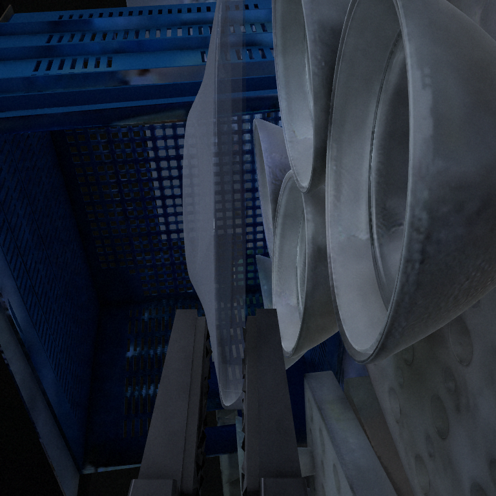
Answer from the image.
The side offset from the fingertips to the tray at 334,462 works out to 8.8 cm right.
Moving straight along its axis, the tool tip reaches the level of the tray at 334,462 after 17.3 cm.
